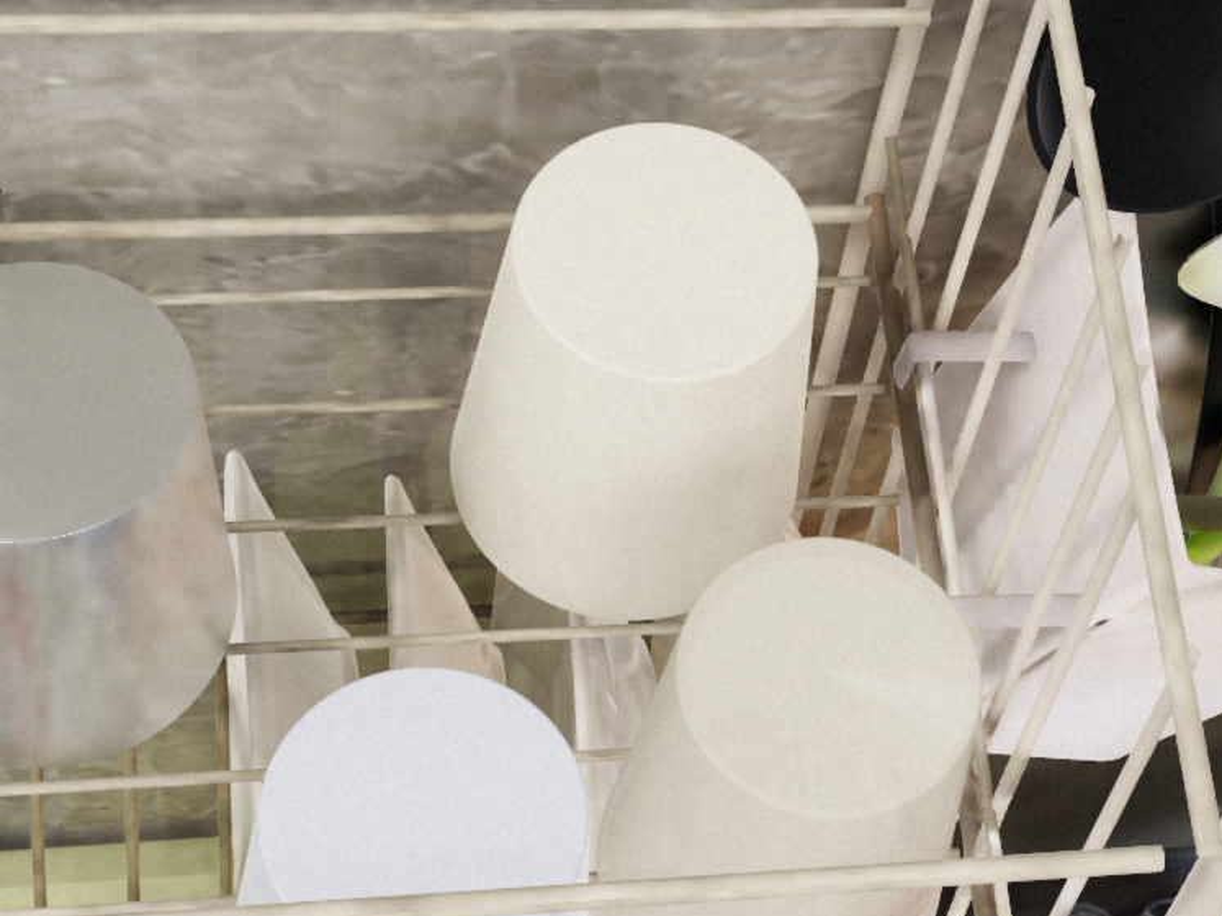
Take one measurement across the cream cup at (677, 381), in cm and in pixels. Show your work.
True size ≈ 6.4 cm
Endpoints: (484, 326), (802, 417)
Size in the image = √((802 - 484)² + (417 - 326)²) = 331 px
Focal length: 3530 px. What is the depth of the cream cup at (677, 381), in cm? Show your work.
Depth = focal length · true size / size in the image = 3530 · 6.4 / 331 = 68.3 cm
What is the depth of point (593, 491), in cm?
67.8
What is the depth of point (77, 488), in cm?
61.9
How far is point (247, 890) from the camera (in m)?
0.597
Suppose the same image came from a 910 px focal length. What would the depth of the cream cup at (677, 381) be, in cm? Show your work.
Depth = focal length · true size / size in the image = 910 · 6.4 / 331 = 17.6 cm
